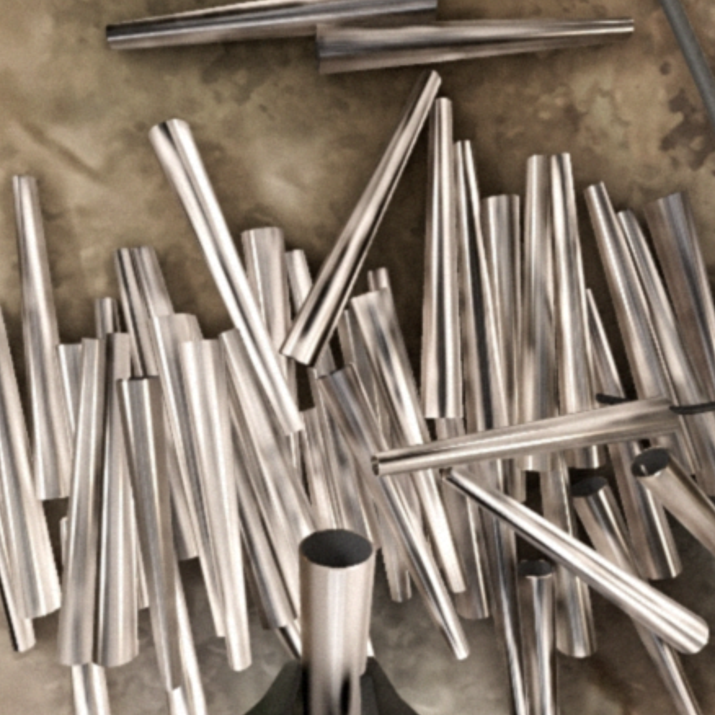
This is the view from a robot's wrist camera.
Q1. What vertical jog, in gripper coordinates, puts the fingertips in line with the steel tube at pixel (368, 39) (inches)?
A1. 10.4 inches up.

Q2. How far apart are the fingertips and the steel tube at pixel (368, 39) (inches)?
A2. Approximately 10.8 inches.

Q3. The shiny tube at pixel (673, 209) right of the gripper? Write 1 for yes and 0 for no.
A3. 1

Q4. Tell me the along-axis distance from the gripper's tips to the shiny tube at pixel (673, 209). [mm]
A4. Approximately 91 millimetres.

